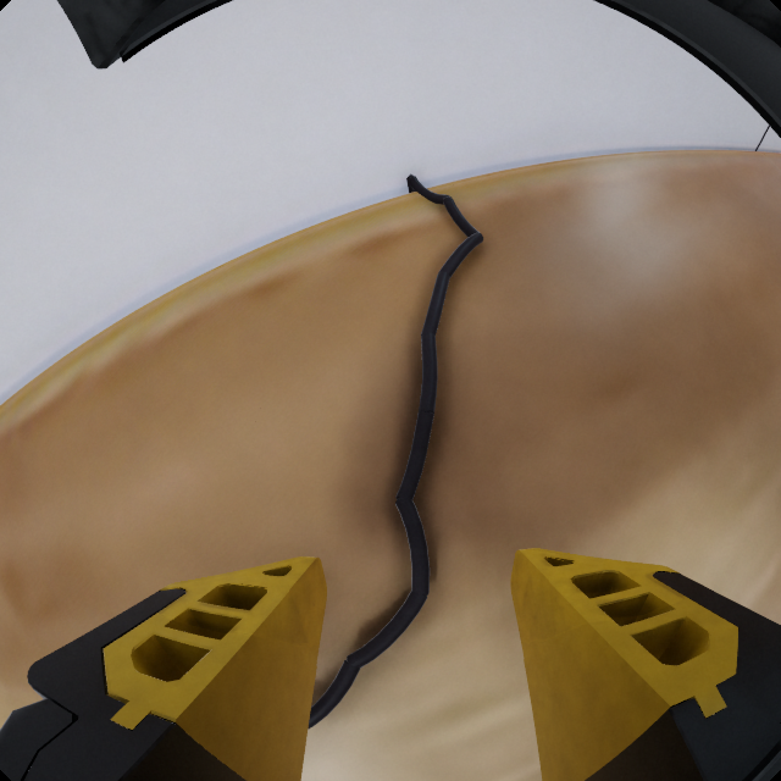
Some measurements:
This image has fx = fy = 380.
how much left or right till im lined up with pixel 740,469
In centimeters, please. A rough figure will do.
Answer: 16 to the right
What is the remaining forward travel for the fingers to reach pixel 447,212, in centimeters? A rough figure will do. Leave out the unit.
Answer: 15
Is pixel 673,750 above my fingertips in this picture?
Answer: no
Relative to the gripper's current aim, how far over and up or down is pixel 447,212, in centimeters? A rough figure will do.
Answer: 2 to the right / 11 up
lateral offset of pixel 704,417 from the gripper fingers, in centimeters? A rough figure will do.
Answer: 14 to the right
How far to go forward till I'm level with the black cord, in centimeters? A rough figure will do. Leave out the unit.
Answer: 4
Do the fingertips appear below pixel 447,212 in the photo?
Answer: yes
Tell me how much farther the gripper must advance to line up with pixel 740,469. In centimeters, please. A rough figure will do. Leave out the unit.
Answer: 5
